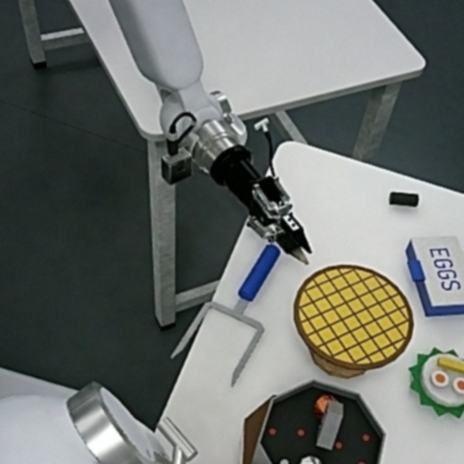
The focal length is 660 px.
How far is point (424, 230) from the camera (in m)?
1.09
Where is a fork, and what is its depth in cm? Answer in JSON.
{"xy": [248, 292], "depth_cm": 94.5}
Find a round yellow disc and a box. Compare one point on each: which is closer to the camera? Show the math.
Round yellow disc: at (347, 305), depth ≈ 87.5 cm
Box: at (443, 286), depth ≈ 98.7 cm
Depths: 87.5 < 98.7
Answer: round yellow disc
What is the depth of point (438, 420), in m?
0.91
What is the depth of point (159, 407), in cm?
162.6
